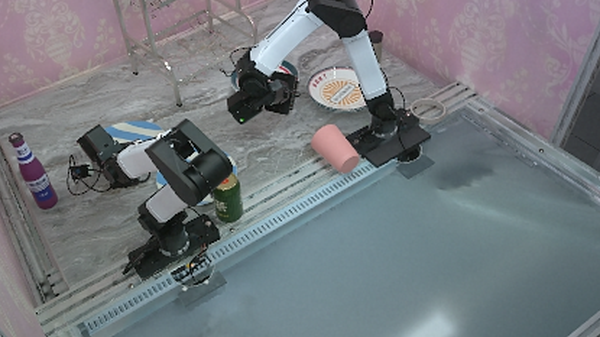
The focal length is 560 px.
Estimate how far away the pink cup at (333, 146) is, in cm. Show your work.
Actual size ≈ 12.6 cm
Endpoints: (318, 131), (354, 167)
Size in the image = sqrt((354 - 318)^2 + (167 - 131)^2) = 51 px
Distance = focal length * actual size / size in the image = 560 * 12.6 / 51 = 138.4 cm
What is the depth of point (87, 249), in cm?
126.6
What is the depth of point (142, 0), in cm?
141.0
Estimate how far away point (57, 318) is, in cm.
115.0
